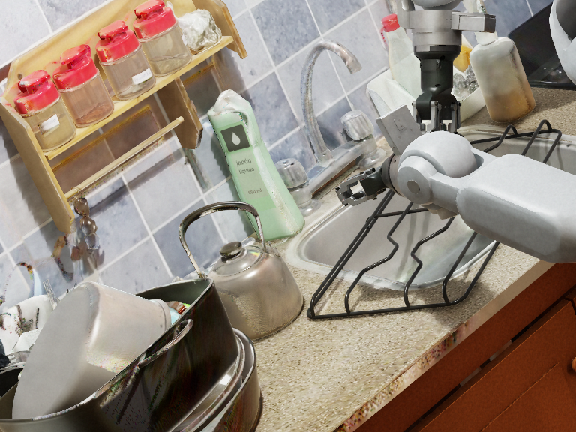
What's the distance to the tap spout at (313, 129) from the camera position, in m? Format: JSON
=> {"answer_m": 2.58}
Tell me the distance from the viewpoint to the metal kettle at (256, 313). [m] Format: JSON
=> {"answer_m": 2.22}
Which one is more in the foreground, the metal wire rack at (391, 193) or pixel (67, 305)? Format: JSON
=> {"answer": "pixel (67, 305)"}
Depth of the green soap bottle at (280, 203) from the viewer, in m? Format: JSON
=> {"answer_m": 2.48}
